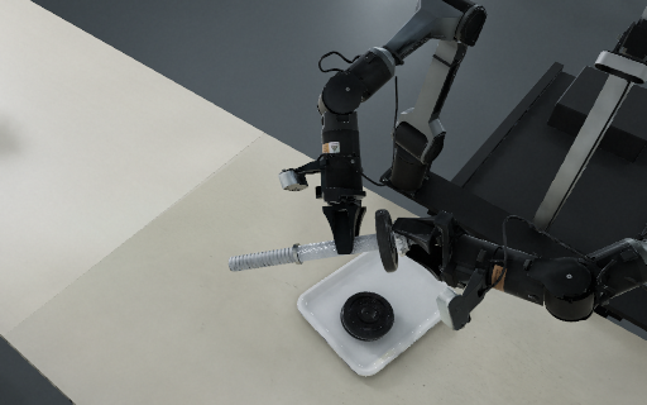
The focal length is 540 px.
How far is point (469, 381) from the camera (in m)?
0.92
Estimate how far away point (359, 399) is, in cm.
89.0
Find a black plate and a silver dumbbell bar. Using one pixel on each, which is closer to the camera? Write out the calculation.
Black plate: at (378, 305), depth ≈ 98.0 cm
Silver dumbbell bar: at (255, 258), depth ≈ 83.1 cm
Depths: 83.1 < 98.0
Closer to the camera: silver dumbbell bar
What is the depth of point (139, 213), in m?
1.13
